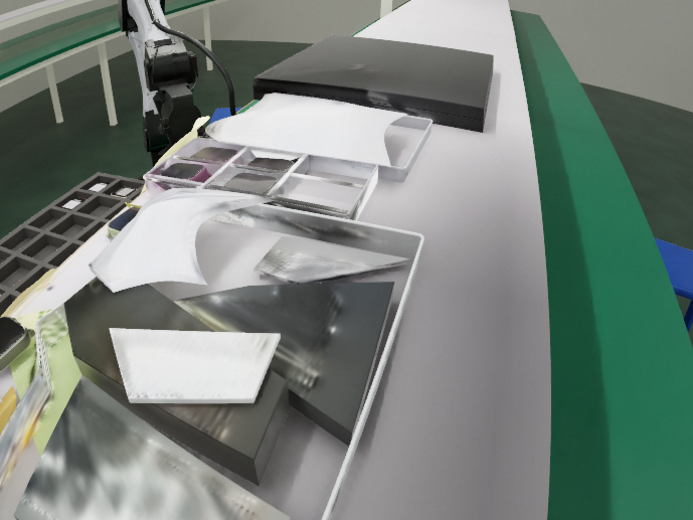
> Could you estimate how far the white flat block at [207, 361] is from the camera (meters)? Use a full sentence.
The estimated depth of the white flat block at [207, 361] from the camera is 0.283 meters.
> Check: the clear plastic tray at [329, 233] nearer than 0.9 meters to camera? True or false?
true
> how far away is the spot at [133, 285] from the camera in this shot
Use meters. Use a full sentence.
The camera's distance to the spot at [133, 285] comes out to 0.341 meters.
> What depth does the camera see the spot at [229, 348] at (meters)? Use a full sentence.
The spot at [229, 348] appears at a camera distance of 0.293 meters.
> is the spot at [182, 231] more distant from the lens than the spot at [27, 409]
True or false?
true
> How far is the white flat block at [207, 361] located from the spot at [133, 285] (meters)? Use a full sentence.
The straight-line distance between the white flat block at [207, 361] and the spot at [133, 285] is 0.100 meters.
